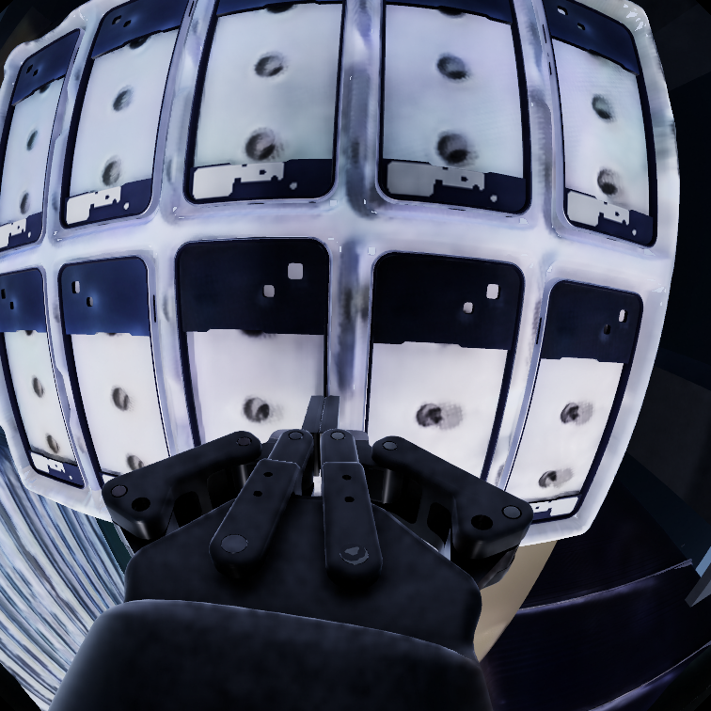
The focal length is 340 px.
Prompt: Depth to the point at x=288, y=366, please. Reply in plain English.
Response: Somewhere near 16.7 cm.

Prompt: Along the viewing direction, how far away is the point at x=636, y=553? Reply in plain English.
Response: About 40.6 cm.

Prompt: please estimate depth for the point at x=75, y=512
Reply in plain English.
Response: The camera is 24.3 cm from the point at x=75, y=512.

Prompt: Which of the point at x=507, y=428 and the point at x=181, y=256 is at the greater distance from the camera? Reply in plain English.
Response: That would be the point at x=507, y=428.

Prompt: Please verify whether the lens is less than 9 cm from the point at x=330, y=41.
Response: no

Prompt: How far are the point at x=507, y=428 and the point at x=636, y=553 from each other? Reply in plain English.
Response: Roughly 60.2 cm in a straight line.

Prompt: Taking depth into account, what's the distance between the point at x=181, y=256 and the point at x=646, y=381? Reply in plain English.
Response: About 26.7 cm apart.

